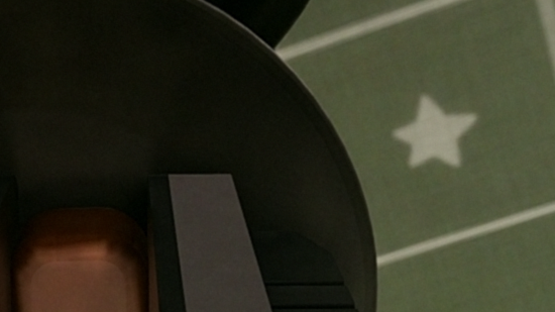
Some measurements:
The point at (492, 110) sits 223 mm from the camera.
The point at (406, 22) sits 213 mm from the camera.
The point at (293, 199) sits 104 mm from the camera.
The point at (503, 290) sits 242 mm from the camera.
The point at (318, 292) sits 86 mm from the camera.
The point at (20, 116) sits 99 mm from the camera.
